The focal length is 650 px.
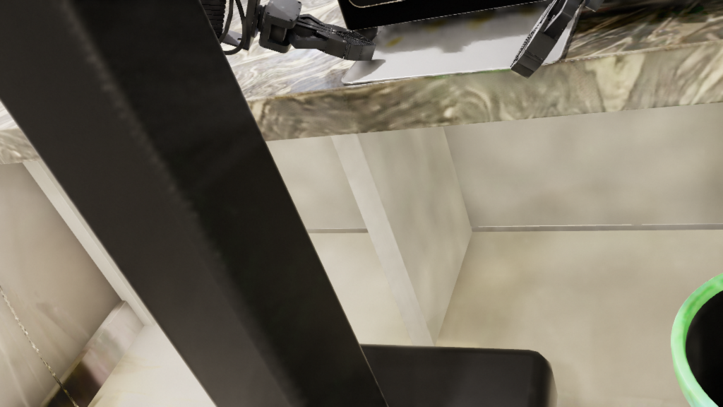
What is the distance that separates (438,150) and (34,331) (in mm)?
1192

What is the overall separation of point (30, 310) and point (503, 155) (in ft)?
4.424

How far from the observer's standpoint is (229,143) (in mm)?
722

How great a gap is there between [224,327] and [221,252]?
0.366 ft

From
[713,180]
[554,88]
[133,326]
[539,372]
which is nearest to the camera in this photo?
[554,88]

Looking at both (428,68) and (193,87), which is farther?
(428,68)

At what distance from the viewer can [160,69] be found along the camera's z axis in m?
0.628

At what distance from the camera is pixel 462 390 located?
1273 millimetres

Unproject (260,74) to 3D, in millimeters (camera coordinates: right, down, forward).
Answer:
(-176, -224, 1137)

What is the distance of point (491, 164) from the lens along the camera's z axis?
1821mm

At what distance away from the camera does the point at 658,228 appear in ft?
5.743

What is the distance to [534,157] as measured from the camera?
1.760 m

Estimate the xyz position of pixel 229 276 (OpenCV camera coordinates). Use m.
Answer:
(-0.143, 0.079, 0.711)

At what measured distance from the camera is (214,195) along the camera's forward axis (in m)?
0.692

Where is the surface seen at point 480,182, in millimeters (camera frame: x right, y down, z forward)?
(341, -60, 1875)

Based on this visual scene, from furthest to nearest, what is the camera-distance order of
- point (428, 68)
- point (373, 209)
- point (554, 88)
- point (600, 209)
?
point (600, 209) > point (373, 209) > point (428, 68) > point (554, 88)

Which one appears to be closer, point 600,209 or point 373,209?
point 373,209

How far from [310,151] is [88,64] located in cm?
146.2

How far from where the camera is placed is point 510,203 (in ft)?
6.191

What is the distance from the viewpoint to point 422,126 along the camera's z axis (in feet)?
3.220

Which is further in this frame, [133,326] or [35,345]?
[133,326]

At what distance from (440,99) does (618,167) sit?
0.934 meters

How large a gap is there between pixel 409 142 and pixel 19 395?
1.215 m
